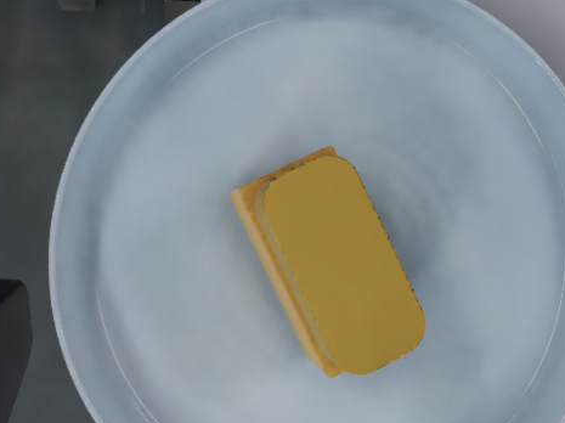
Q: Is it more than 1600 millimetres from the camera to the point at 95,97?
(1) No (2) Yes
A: 1
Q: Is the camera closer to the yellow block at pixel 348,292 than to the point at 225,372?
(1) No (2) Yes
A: 2
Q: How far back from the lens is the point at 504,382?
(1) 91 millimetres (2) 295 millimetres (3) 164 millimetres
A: 2
